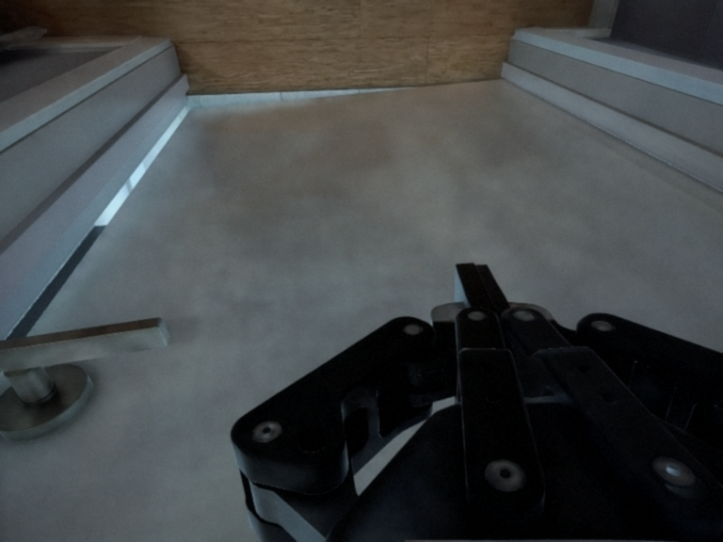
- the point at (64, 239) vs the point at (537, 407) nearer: The point at (537, 407).
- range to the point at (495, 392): 9 centimeters.
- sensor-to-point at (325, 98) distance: 111 centimeters.
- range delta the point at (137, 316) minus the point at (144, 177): -31 centimeters.
